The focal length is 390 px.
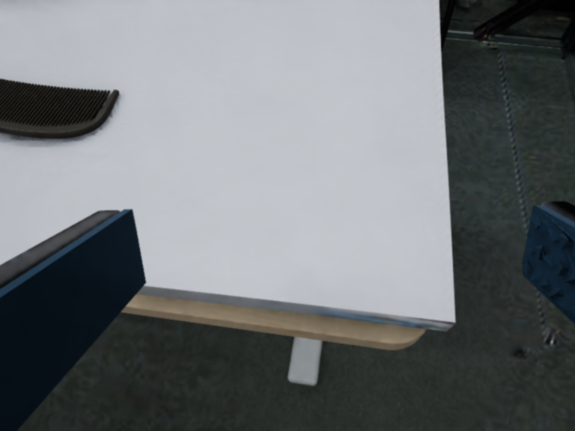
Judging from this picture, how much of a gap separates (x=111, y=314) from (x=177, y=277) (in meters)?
0.138

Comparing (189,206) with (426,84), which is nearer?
(189,206)

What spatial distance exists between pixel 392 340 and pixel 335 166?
0.113m

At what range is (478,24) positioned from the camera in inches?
51.63

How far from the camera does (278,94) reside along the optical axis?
293 millimetres

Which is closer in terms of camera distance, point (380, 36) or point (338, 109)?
point (338, 109)

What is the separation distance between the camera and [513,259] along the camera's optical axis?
2.847 ft

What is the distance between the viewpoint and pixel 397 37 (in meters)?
0.319

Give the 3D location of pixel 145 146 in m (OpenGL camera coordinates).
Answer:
(-0.098, 0.048, -0.276)

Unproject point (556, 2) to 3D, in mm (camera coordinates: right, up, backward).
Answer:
(914, 723, -1254)

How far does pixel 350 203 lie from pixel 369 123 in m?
0.069

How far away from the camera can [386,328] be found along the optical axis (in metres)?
0.221

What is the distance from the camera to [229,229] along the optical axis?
0.769 feet

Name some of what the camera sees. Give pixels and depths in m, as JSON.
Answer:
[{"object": "dark brown comb", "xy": [66, 116], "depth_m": 0.288}]

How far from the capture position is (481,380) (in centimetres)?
74.6

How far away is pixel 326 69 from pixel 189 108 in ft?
0.363

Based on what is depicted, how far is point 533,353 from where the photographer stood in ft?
2.502

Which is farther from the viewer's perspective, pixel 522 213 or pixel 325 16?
pixel 522 213
